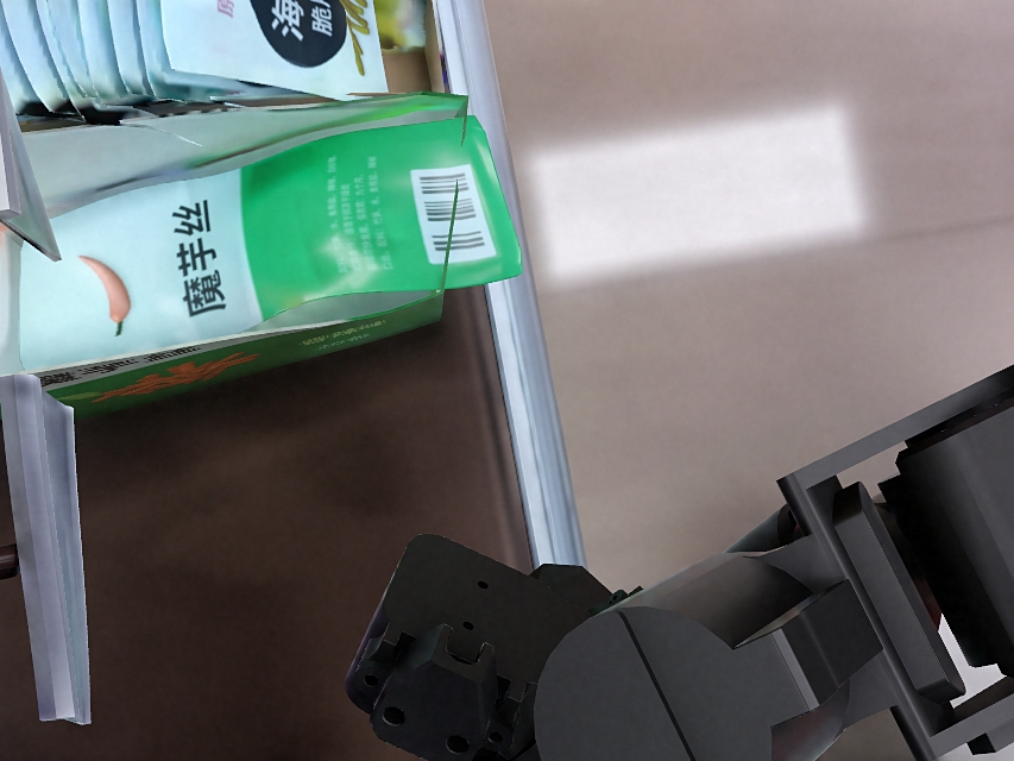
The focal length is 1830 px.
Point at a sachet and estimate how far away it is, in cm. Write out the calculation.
Position in the image: (287, 222)
Edges: (20, 287), (502, 191)
Span in pixels = sqrt((502 - 20)**2 + (287 - 191)**2) = 491 px
Physical span ~ 17.2 cm
Distance from the camera = focal length * physical span / span in pixels = 1830 * 17.2 / 491 = 64.1 cm
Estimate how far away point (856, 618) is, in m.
0.430
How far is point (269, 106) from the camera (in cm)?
62.1
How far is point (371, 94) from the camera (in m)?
0.660
